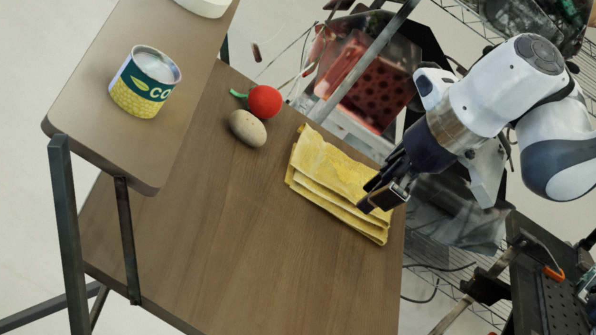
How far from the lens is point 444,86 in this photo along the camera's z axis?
1674 millimetres

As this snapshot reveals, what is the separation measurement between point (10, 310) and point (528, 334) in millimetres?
1051

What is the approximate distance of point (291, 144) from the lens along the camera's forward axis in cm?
190.9

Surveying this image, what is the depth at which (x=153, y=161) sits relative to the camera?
1.398 m

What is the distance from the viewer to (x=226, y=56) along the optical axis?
6.474ft

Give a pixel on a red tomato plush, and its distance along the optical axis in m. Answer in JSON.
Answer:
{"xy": [267, 100], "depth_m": 1.877}

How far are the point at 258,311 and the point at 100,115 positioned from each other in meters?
0.319

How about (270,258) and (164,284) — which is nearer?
(164,284)

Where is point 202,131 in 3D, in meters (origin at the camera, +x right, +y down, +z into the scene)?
(-0.133, -0.051, 1.781)

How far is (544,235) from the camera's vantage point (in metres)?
2.048

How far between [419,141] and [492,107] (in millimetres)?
124

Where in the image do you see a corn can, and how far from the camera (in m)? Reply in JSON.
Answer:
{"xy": [159, 77], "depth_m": 1.440}

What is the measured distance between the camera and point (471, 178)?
5.475 feet

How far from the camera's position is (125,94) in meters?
1.433

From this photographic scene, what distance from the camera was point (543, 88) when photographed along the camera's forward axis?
1578 millimetres

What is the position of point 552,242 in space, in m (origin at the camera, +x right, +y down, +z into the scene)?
(0.409, 0.121, 2.047)

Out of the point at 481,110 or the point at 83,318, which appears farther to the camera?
the point at 481,110

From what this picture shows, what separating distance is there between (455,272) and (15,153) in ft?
4.459

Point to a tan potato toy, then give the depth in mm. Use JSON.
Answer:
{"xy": [242, 123], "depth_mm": 1809}
